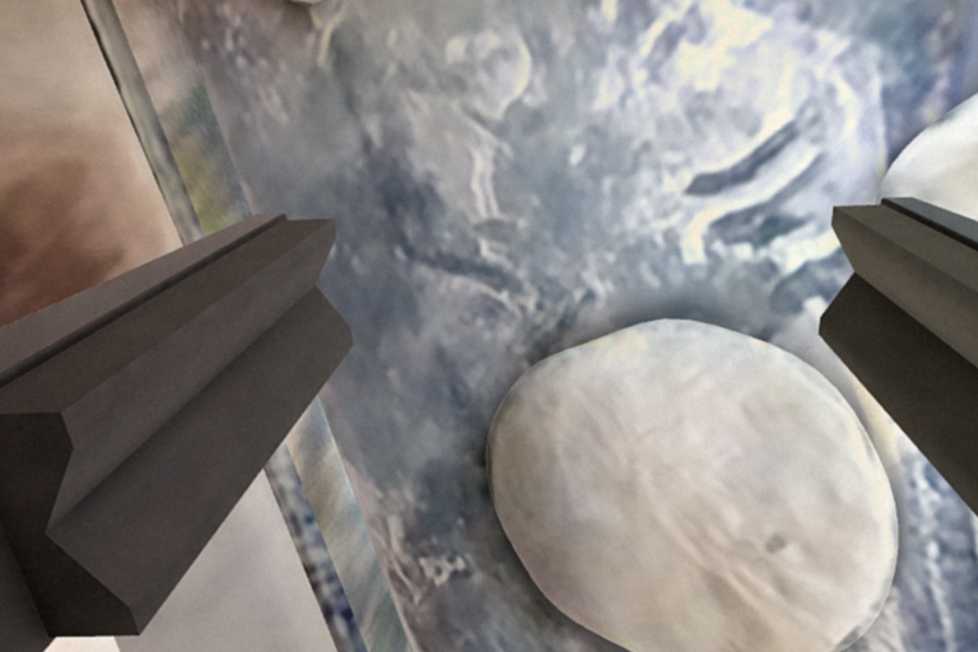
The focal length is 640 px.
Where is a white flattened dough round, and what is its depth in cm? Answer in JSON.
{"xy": [785, 546], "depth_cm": 22.4}
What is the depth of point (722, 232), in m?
0.23
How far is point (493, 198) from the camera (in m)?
0.25
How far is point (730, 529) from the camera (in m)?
0.23
